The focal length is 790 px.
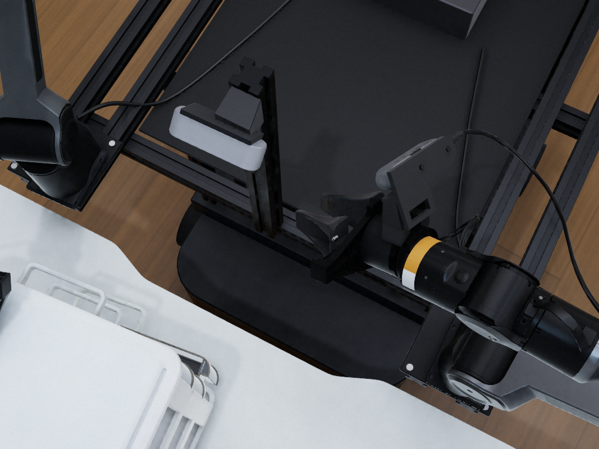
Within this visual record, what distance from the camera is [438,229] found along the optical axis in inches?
43.41

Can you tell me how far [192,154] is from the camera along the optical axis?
3.770 ft

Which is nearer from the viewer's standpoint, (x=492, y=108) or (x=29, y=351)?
(x=29, y=351)

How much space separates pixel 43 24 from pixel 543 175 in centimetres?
137.4

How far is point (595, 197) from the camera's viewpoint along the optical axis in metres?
1.933

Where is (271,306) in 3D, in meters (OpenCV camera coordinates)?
(-0.059, 0.173, 1.663)

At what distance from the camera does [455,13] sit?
1156 millimetres

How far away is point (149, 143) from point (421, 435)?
56.6 cm

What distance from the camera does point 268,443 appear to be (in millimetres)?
1038

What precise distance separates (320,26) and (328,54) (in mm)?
53

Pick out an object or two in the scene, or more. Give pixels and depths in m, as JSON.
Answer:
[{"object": "black wires", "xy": [464, 159], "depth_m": 1.131}]

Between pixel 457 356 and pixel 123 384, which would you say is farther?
pixel 457 356

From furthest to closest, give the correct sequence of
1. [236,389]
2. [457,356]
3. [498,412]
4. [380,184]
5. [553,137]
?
[553,137] → [498,412] → [236,389] → [457,356] → [380,184]

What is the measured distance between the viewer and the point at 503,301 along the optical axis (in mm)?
681

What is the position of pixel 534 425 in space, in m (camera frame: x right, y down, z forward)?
(0.524, 0.448, 1.756)

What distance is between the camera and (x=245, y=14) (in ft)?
4.032

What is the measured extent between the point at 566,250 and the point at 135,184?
106.5cm

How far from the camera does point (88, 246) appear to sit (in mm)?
1132
